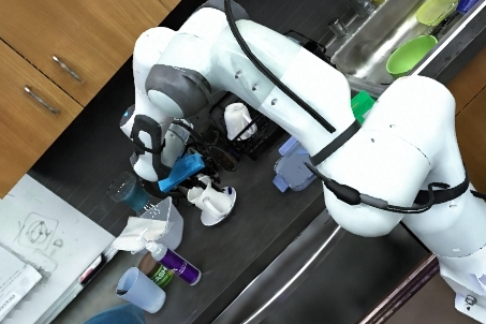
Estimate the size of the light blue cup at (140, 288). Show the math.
True size ≈ 13.8 cm
Endpoints: (121, 278), (164, 301)
Size in the image = √((164 - 121)² + (301 - 278)²) = 49 px
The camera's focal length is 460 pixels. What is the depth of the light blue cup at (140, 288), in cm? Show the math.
Distance = focal length · true size / size in the image = 460 · 13.8 / 49 = 129.6 cm
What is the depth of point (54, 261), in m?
1.860
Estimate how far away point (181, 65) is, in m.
0.689
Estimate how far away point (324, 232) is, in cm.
115.7
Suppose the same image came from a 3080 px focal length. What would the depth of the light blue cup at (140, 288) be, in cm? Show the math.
Distance = focal length · true size / size in the image = 3080 · 13.8 / 49 = 867.4 cm
